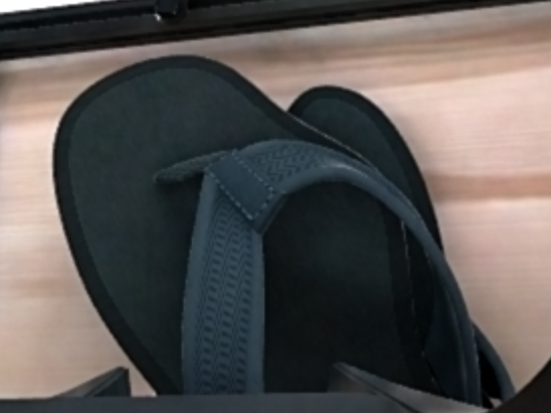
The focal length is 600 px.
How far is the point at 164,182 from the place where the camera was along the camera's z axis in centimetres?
22.9

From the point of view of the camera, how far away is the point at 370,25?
0.991 feet

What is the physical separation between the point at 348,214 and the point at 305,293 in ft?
0.109

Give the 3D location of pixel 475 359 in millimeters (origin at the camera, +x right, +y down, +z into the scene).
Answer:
(61, 46, 207)

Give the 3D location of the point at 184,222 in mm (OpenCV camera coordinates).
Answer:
(-35, 5, 231)

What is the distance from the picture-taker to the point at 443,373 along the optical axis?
0.233m

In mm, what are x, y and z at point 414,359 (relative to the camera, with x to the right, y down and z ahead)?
(47, 51, 227)

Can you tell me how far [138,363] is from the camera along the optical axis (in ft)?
0.730

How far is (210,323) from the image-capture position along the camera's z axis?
7.38 inches

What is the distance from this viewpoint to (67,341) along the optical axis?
280mm

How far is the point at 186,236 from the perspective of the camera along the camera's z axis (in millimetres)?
230

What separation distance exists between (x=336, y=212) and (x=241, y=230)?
4.9cm

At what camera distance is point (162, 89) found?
241mm

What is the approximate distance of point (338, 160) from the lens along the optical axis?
0.205 m
